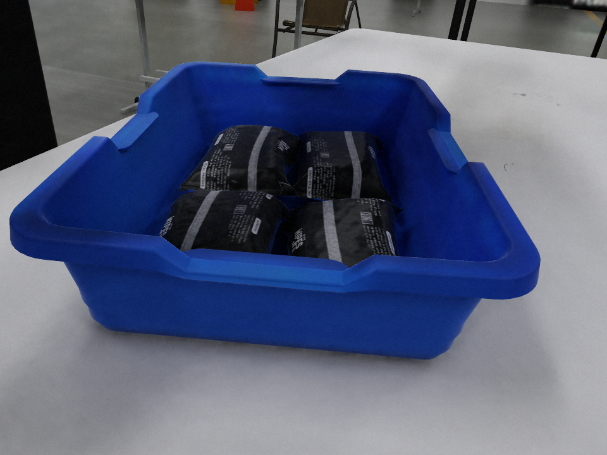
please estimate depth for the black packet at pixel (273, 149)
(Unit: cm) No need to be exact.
~38 centimeters
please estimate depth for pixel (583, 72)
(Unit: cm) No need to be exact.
~86 centimeters
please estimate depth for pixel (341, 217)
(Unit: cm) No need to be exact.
~29 centimeters
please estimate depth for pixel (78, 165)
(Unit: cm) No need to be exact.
~24 centimeters
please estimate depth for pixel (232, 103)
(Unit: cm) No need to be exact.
~46 centimeters
